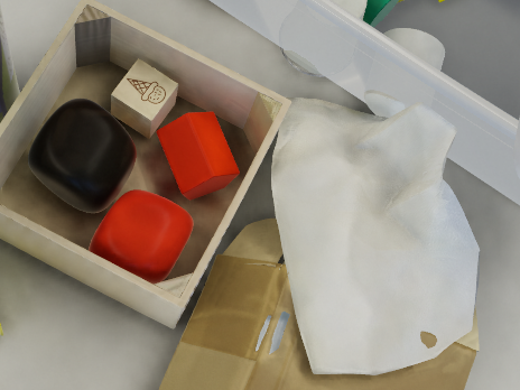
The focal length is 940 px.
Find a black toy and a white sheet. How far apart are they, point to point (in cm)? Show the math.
Black toy: pixel (101, 149), depth ~ 50.7 cm
White sheet: pixel (368, 209), depth ~ 51.1 cm
Gap in the image plane ~ 14.8 cm
Depth gap = 51.1 - 50.7 = 0.4 cm
Total distance = sqrt(gap in the image plane**2 + depth gap**2) = sqrt(14.8**2 + 0.4**2) = 14.8 cm
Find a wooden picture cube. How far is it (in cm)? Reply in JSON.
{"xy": [150, 98], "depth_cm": 53.9}
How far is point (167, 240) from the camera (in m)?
0.50
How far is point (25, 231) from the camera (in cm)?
49.0
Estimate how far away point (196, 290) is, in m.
0.54
